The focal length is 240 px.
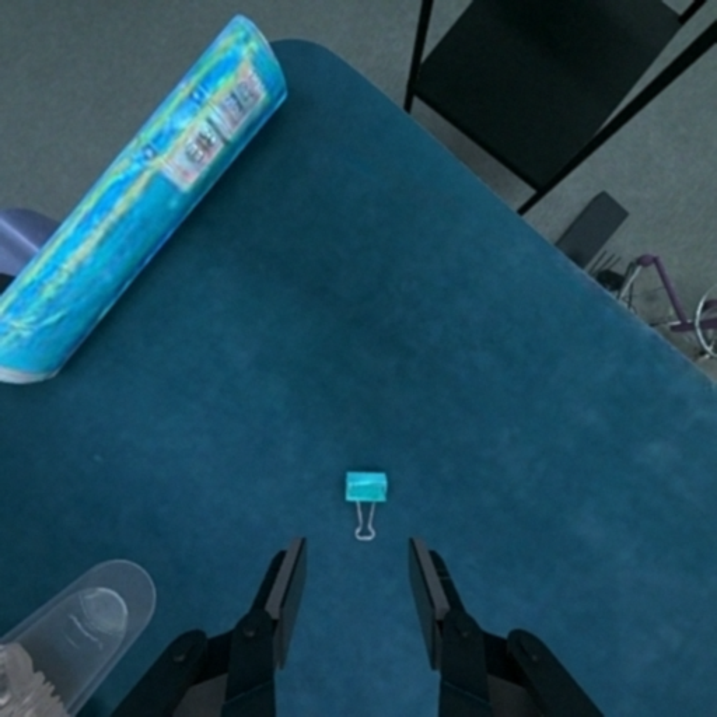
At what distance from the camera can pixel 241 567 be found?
201mm

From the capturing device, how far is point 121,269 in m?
0.18

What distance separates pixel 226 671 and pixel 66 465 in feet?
0.80

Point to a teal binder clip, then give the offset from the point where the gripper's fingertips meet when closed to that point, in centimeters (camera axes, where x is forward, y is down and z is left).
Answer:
(357, 482), offset (6.9, -0.3, 0.0)

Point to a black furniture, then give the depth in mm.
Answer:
[527,69], 555 mm

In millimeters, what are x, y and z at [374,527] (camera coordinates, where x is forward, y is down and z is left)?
(202, 142, -14)

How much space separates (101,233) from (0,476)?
0.746 feet

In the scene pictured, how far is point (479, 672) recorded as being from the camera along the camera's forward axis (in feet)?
0.22

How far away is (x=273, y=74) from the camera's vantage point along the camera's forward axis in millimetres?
176

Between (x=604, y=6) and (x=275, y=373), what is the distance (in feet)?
3.63

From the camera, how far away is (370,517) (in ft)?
0.65

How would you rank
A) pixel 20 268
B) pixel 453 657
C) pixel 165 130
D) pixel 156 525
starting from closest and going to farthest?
1. pixel 453 657
2. pixel 165 130
3. pixel 156 525
4. pixel 20 268

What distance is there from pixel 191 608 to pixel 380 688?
6.75 inches

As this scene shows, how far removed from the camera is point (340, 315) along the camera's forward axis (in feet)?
0.67

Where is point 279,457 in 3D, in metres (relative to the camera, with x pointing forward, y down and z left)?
(0.203, 0.083, 0.067)

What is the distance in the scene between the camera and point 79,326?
18.0 cm

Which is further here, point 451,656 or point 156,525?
point 156,525

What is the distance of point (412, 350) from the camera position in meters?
0.20

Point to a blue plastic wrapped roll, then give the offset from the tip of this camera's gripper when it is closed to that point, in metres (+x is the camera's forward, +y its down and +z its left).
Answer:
(206, 119), offset (0.046, -0.266, 0.105)

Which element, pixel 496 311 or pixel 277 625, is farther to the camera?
pixel 496 311
